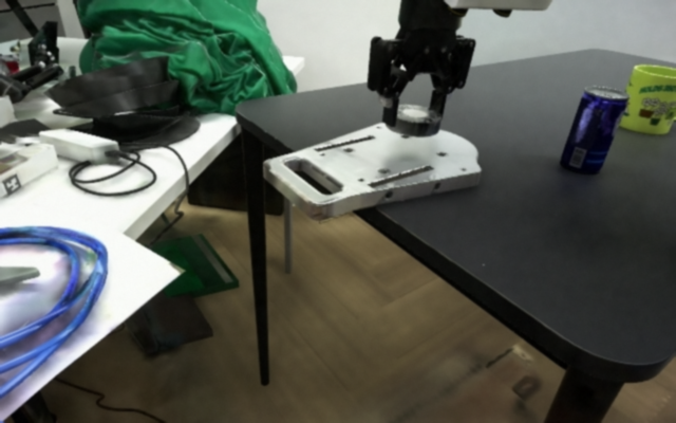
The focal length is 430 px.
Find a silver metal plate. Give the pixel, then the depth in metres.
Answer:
(351,168), 0.519 metres

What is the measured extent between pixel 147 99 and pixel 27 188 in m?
0.211

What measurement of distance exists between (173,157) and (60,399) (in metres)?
0.858

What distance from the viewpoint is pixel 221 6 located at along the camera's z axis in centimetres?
81.0

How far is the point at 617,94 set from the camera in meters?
0.557

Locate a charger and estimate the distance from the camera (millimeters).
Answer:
[69, 140], 591 millimeters

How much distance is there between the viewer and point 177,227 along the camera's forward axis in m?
1.762

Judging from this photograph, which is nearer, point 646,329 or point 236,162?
point 646,329

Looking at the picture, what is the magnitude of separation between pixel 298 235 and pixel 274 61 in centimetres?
91.8

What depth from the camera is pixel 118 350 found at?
1.230m

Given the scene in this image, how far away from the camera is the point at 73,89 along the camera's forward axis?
61.7cm

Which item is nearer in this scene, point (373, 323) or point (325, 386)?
point (325, 386)

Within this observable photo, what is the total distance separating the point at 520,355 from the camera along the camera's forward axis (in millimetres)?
1284

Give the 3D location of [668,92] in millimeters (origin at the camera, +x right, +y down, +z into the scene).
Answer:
(527, -190, 694)

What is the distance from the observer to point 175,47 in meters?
0.755

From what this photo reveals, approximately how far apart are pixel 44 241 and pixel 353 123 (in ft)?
1.498

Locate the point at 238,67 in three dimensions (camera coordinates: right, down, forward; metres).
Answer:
(-0.182, -0.263, 0.791)

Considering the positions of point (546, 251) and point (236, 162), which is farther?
point (236, 162)

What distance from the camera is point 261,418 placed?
107.7cm

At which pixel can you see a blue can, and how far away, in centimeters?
[597, 118], 54.7 centimeters
